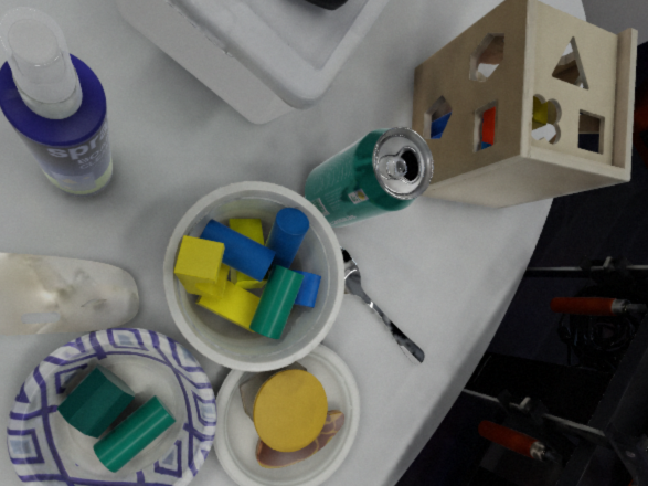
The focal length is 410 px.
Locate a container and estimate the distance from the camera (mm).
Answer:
(49, 57), 168 mm

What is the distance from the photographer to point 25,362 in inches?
11.77

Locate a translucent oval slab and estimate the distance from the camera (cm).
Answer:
(2,295), 29.8 cm

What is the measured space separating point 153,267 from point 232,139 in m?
0.140

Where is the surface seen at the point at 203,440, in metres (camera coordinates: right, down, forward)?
(-0.101, 0.165, 0.317)

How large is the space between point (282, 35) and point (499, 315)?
408 millimetres

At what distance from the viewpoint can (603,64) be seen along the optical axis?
430 millimetres

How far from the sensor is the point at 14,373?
29.5cm

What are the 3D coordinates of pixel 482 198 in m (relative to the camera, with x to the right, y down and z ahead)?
(0.174, -0.044, 0.492)

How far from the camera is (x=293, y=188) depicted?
420 millimetres

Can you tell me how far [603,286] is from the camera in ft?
2.123

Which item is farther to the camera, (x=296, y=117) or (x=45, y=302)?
(x=296, y=117)

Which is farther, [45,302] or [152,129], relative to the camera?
[152,129]

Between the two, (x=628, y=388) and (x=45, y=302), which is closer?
(x=45, y=302)

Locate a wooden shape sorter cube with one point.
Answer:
[540,29]

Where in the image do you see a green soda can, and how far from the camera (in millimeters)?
(392, 168), 329 millimeters

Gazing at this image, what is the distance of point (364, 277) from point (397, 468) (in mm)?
217

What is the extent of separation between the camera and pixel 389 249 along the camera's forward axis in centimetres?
46.4

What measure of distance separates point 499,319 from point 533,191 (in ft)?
0.534

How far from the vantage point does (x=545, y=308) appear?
1.675 meters

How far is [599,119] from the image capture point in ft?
1.455
